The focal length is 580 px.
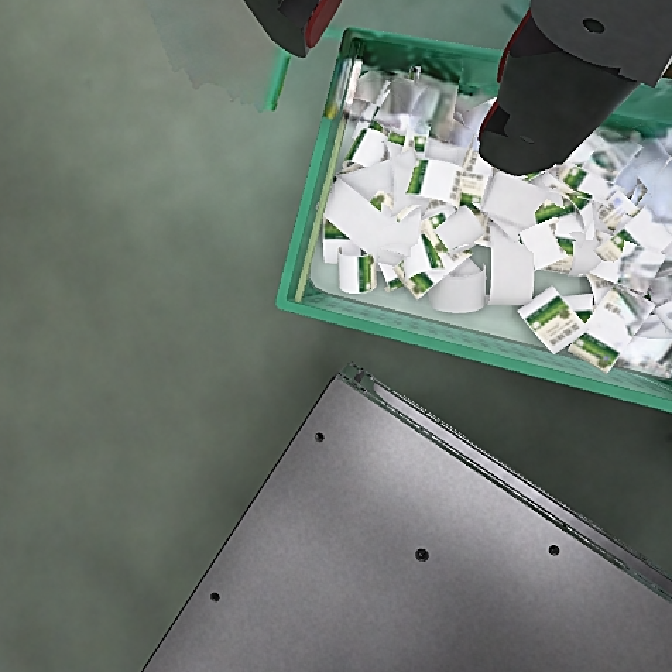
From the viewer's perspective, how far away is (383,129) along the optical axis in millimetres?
764

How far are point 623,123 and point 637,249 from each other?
17.6 centimetres

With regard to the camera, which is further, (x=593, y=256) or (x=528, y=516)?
(x=593, y=256)

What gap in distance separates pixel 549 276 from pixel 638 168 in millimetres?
167

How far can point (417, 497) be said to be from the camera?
1.904 feet

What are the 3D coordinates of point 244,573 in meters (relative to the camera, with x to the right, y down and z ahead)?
(-0.094, 0.239, 0.604)

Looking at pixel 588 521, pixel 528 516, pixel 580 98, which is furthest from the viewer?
pixel 588 521

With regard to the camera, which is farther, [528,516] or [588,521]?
[588,521]

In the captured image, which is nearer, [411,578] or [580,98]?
[580,98]

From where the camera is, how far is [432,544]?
581 millimetres

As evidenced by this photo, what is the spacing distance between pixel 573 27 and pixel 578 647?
579mm

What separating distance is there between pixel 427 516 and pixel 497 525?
0.215 ft

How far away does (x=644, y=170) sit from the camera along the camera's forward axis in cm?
72.3

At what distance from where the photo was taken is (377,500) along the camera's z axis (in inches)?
23.03

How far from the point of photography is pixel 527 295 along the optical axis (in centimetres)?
73.9

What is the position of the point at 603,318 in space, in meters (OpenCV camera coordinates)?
(0.327, -0.025, 0.732)

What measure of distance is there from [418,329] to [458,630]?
353 millimetres

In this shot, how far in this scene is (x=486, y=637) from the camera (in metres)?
0.580

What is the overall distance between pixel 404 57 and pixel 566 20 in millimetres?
673

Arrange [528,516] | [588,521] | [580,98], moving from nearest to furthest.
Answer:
1. [580,98]
2. [528,516]
3. [588,521]

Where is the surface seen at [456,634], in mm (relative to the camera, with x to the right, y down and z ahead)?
(112, 280, 583)

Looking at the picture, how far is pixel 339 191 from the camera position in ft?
2.481

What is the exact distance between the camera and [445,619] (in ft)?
1.914
